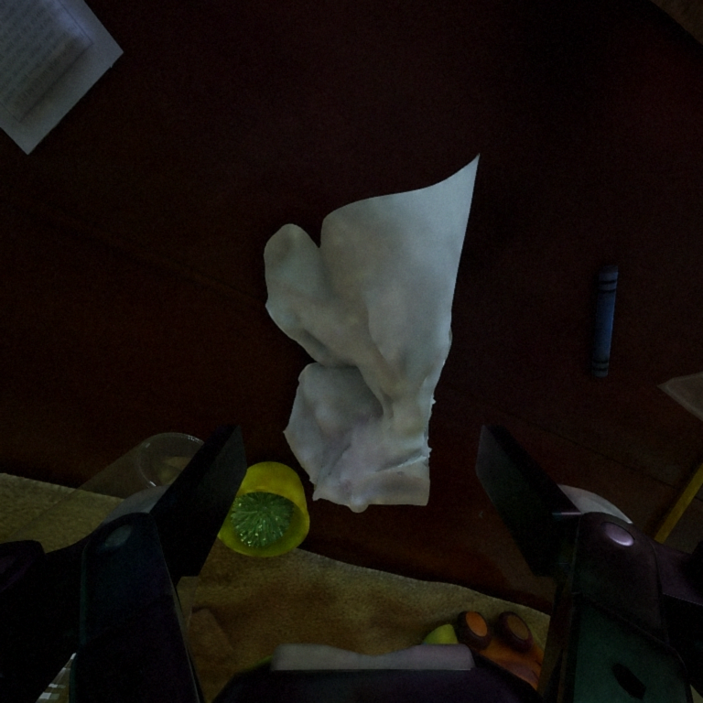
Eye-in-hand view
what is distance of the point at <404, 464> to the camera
137 millimetres
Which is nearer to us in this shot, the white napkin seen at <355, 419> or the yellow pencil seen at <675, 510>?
the white napkin
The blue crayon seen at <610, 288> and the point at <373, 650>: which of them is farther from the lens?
the point at <373, 650>
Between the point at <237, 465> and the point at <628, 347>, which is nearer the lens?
the point at <237, 465>
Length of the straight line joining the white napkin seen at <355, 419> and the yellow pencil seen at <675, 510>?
309 millimetres
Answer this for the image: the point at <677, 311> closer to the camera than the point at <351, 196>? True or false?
false
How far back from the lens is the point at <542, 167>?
147 millimetres
